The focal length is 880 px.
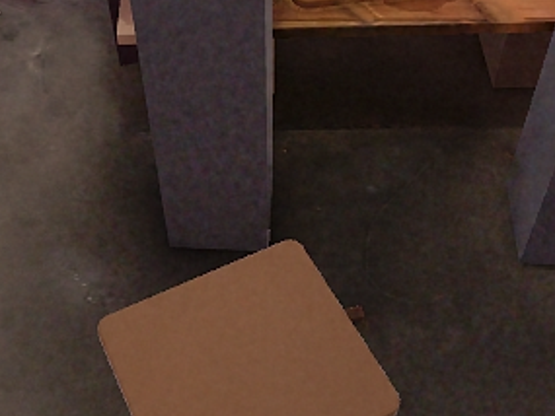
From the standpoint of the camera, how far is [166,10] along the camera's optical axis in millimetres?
896

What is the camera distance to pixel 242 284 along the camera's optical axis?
0.95m

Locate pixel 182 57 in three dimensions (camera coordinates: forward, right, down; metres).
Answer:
(0.950, -0.104, -0.165)

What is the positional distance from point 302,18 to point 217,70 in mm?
270

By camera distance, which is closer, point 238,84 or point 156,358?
point 156,358

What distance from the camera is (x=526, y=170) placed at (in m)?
1.21

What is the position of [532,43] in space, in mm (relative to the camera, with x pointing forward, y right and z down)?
(1363, 386, -251)

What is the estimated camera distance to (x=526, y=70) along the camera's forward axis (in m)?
1.41

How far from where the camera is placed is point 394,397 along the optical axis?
876 mm

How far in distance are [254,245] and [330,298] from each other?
315 mm

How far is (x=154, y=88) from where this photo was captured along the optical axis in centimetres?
99.1

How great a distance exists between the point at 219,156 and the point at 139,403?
13.35 inches

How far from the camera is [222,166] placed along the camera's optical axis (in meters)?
1.10

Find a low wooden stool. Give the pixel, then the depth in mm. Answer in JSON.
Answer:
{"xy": [252, 403], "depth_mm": 870}

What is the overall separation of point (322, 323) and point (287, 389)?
8.1 cm

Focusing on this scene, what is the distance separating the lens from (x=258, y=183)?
1.13m
